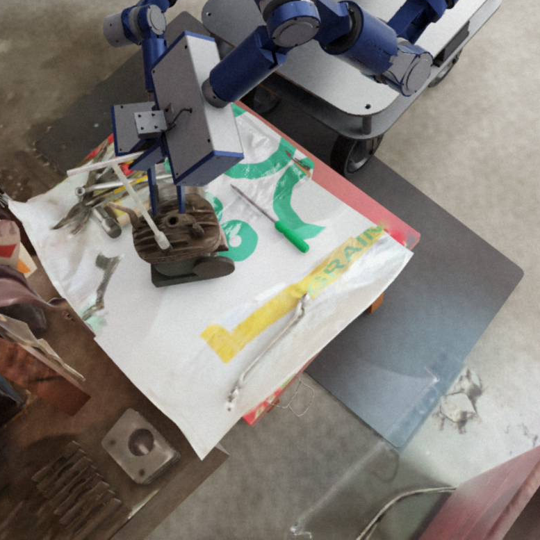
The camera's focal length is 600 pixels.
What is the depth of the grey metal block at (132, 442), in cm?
111.9
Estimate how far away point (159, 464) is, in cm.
108.2
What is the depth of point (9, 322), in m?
0.692
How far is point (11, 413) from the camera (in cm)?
118.0
